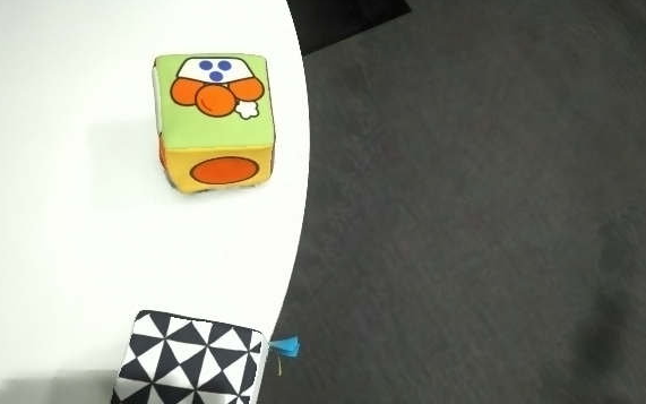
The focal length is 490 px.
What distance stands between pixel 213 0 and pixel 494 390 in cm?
102.8

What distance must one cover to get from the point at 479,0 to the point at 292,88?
127.4 centimetres

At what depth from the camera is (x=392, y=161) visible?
1.281 meters

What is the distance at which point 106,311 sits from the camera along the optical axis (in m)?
0.374

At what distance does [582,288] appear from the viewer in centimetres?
123.8

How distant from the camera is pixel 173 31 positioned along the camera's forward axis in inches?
18.26

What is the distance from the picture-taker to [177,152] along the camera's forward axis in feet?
1.121

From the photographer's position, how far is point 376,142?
129.3cm

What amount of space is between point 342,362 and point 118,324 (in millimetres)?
792

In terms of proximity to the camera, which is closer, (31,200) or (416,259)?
(31,200)

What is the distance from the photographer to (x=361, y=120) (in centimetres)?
130.8

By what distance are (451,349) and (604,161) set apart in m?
0.732

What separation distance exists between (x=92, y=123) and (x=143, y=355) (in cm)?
21.8

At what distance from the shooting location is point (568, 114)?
141.9 cm

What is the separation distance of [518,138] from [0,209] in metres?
1.270

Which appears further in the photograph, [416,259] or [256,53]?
[416,259]

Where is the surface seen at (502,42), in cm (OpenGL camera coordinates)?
(54.0, 47.7, -147.2)

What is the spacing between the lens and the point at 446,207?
4.130ft

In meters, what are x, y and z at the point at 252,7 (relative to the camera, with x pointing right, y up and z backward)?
(-0.066, 0.185, -0.486)

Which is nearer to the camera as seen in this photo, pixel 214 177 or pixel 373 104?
pixel 214 177

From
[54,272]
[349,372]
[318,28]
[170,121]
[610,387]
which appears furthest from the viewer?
[318,28]

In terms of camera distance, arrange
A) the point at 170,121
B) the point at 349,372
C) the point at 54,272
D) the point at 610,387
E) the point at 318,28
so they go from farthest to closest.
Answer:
the point at 318,28 > the point at 610,387 > the point at 349,372 > the point at 54,272 > the point at 170,121

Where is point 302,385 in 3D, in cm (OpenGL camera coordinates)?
(-4.3, -39.8, -106.3)
